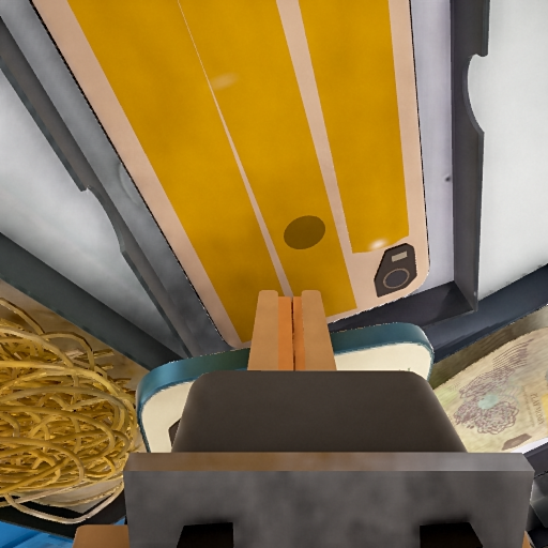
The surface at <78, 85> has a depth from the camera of 5 in.
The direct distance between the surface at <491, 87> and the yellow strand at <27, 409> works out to 7 in.
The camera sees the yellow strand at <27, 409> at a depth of 7 in.
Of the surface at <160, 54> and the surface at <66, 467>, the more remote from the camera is the surface at <66, 467>.
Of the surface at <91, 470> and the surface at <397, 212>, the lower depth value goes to the surface at <397, 212>.
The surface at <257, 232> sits 6 in from the camera.
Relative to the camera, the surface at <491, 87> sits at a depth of 6 in.
